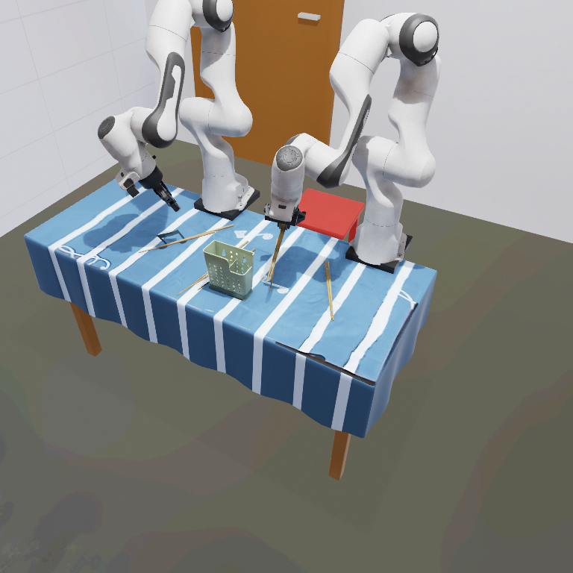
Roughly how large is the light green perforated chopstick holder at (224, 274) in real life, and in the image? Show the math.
Real size ≈ 14.7 cm
Opposite edges: (205, 260), (252, 275)
Apparent size = √((252 - 205)² + (275 - 260)²) = 49 px
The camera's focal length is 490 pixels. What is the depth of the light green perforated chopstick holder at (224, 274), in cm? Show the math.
Distance from the camera = focal length · real size / apparent size = 490 · 14.7 / 49 = 147.0 cm
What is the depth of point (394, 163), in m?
1.39
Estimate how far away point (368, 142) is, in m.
1.43
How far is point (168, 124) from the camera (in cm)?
136.4
